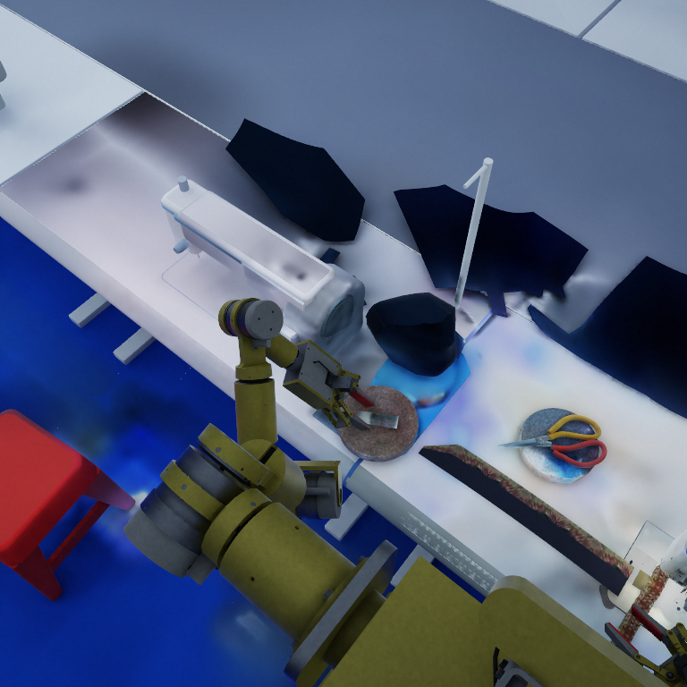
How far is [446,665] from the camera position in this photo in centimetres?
60.3

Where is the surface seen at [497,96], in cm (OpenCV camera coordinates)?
(44.2, -70.8, 190.7)

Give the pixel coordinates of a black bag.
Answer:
(427, 317)

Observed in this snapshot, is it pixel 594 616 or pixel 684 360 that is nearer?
pixel 594 616

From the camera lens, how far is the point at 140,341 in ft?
7.622

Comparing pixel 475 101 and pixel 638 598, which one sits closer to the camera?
pixel 638 598

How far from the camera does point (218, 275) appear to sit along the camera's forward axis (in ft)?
5.141

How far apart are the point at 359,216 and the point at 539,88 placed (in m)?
0.740

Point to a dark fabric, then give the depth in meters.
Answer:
(322,207), 1.609 meters

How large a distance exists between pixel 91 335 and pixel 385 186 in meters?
1.259

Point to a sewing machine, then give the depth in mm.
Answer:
[338,316], 1307 mm

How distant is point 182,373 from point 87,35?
1.116 metres

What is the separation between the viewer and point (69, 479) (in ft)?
5.627

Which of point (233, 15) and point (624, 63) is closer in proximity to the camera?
point (624, 63)

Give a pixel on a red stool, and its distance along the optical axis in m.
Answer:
[36, 469], 1.726 m

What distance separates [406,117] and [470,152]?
0.217m

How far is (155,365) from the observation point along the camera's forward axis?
230.5cm

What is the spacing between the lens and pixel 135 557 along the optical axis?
1.951 meters

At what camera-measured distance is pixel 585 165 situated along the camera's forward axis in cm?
175.1

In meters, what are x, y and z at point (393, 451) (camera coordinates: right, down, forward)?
(0.097, 0.210, 1.296)

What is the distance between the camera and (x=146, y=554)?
735 millimetres
